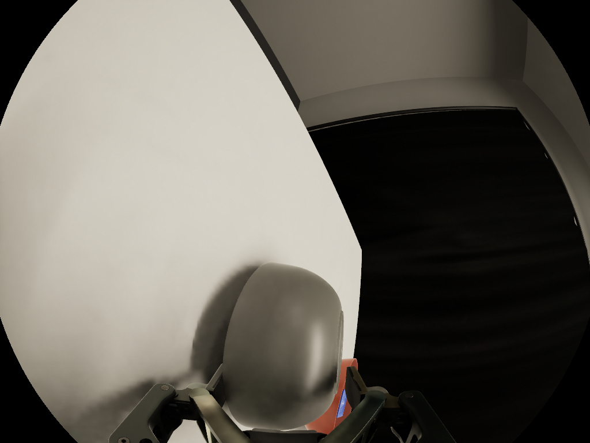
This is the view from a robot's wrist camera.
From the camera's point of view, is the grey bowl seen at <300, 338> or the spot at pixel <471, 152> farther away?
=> The spot at pixel <471, 152>
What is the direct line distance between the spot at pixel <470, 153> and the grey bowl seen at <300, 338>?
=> Approx. 1.473 m
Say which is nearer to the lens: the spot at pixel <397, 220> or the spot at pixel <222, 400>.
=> The spot at pixel <222, 400>
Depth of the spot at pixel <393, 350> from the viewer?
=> Approx. 0.726 m
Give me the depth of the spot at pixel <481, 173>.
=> Approx. 0.876 m
